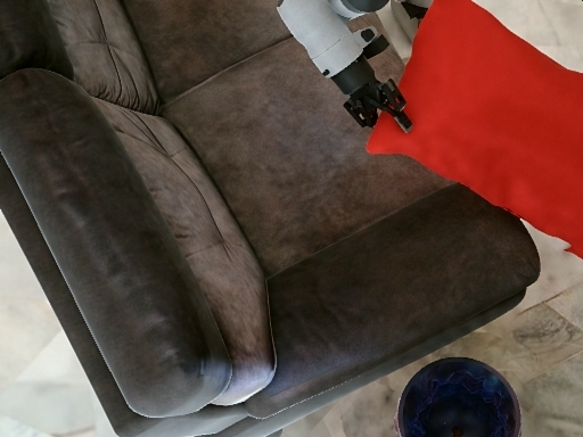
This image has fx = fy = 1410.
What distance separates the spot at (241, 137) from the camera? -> 3.05 m
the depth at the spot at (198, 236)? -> 2.79 m
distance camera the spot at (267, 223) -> 3.00 m
